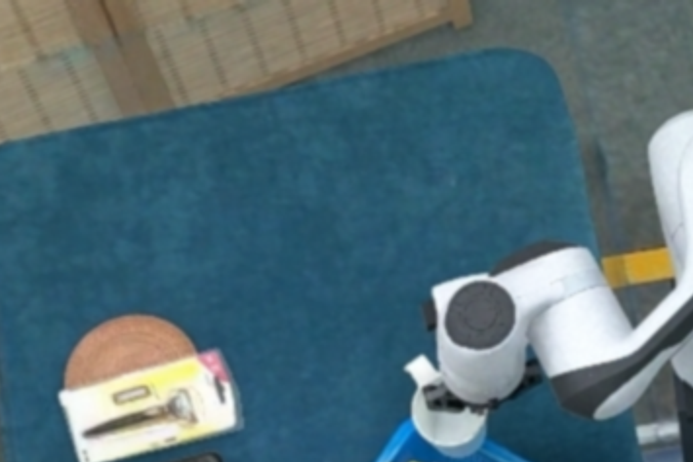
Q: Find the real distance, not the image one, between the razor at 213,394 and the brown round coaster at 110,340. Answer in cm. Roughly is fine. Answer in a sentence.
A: The distance is about 14 cm.
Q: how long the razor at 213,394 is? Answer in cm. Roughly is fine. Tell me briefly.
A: 20 cm, roughly.
